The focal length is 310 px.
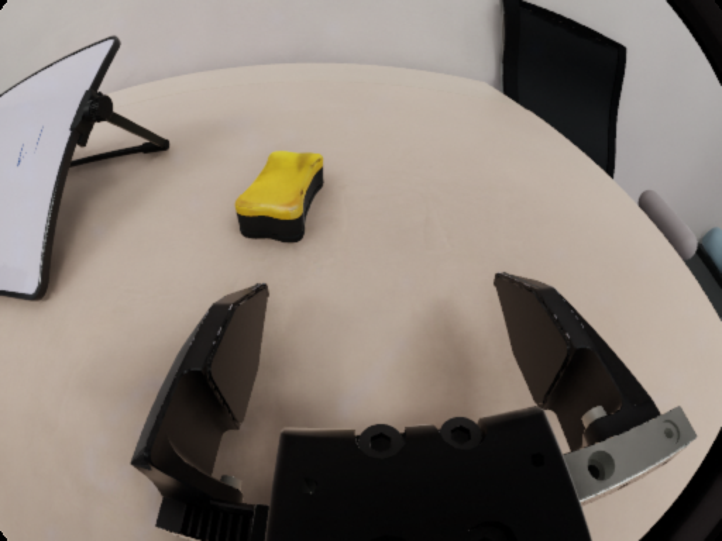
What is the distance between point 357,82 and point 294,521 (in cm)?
51.7

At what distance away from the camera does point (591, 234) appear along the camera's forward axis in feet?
0.644

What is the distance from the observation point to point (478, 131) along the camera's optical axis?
31.2 centimetres

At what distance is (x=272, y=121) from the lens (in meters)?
0.282

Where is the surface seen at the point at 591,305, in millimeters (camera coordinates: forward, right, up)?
(146, 137, -21)

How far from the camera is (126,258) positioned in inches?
5.63

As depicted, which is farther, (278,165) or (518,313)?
(278,165)

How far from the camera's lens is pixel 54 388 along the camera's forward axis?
85 millimetres

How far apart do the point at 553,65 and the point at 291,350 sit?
2.778ft

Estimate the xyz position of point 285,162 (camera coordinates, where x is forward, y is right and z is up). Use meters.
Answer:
(0.175, -0.046, 0.066)

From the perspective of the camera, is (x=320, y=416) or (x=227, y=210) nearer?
(x=320, y=416)

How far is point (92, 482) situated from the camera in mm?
65

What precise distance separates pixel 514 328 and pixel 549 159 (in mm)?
291

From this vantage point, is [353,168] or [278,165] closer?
[278,165]

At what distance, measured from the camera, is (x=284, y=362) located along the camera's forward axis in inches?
4.51

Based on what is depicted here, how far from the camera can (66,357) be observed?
97 mm

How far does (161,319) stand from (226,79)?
50.8 centimetres

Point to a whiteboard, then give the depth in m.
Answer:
(61, 97), 0.122 m
